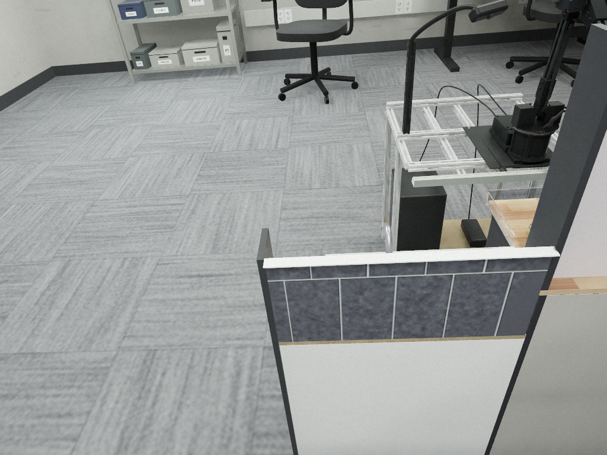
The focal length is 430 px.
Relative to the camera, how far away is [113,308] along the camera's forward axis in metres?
1.635

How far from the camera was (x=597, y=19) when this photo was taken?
2.629 feet

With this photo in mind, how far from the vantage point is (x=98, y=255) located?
191.1 centimetres

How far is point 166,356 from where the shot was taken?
4.708 ft

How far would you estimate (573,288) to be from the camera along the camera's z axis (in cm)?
74.1

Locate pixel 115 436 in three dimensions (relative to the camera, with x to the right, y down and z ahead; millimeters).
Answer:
(-537, 598, 1221)

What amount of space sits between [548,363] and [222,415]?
0.870 m

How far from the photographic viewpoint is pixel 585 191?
65.6 cm

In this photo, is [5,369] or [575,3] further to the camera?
[5,369]

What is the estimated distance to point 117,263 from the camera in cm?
185.3

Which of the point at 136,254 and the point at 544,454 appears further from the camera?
the point at 136,254

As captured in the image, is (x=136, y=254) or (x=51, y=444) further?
(x=136, y=254)

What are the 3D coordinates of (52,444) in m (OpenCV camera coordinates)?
(-0.714, 0.618, 1.217)

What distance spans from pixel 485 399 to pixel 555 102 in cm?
71.4

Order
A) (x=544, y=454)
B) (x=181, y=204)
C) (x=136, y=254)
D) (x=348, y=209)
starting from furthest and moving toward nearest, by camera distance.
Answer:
(x=181, y=204) > (x=348, y=209) > (x=136, y=254) > (x=544, y=454)

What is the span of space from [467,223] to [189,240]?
119.8cm

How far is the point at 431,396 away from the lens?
0.940 meters

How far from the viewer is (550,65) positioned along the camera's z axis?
95.4 centimetres

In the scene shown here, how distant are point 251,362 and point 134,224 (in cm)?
105.6

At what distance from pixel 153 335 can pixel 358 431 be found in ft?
2.715

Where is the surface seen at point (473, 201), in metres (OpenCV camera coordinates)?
(0.802, -0.125, 2.022)

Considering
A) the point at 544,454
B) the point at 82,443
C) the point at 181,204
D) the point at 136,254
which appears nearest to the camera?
the point at 544,454

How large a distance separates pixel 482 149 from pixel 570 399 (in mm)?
637
